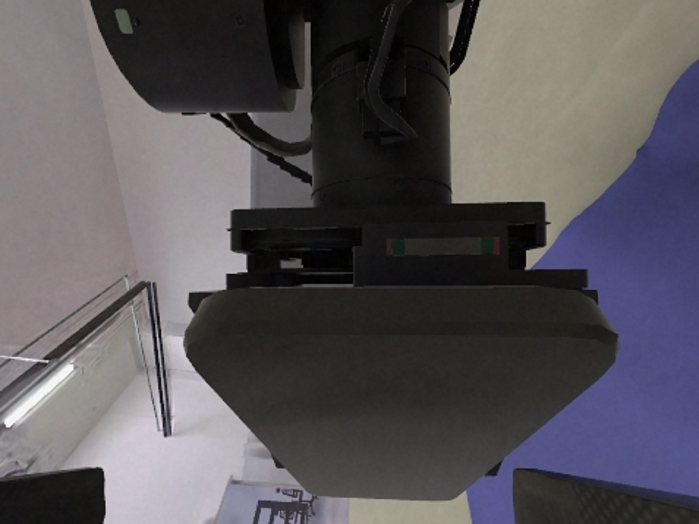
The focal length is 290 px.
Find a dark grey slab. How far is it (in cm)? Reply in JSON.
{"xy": [365, 425], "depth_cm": 7.4}
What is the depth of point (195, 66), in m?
0.107
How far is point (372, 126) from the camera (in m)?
0.089
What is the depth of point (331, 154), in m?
0.100
